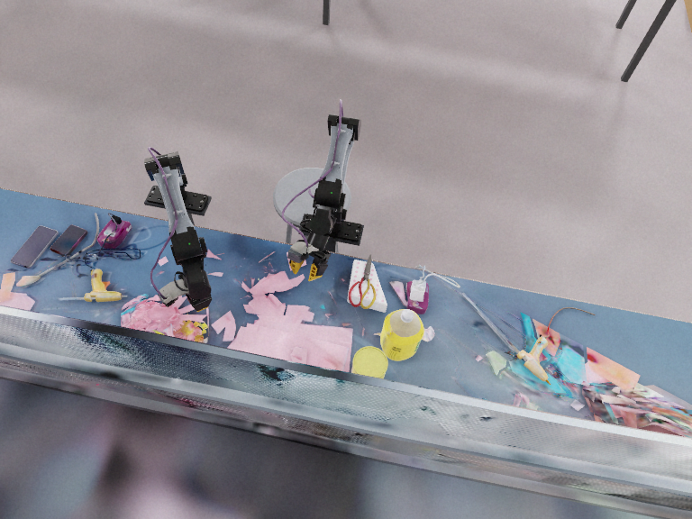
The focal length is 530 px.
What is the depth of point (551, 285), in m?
2.60
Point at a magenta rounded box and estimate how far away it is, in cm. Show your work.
Location: (116, 237)
Opposite edges: (109, 248), (128, 221)
Apparent size = √((128 − 109)² + (248 − 221)²) = 33 px
Actual size ≈ 10.5 cm
Distance from the camera = focal length × actual size ÷ apparent size = 530 × 10.5 ÷ 33 = 168.6 cm
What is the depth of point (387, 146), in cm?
307.0
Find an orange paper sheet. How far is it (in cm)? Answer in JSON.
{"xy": [626, 376], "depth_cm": 155.6}
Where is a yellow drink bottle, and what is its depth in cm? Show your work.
Location: (405, 336)
Opposite edges: (382, 330), (421, 340)
Apparent size = √((421 − 382)² + (340 − 330)²) = 40 px
Actual size ≈ 11.4 cm
Distance from the camera = focal length × actual size ÷ apparent size = 530 × 11.4 ÷ 40 = 151.1 cm
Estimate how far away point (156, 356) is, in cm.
110.8
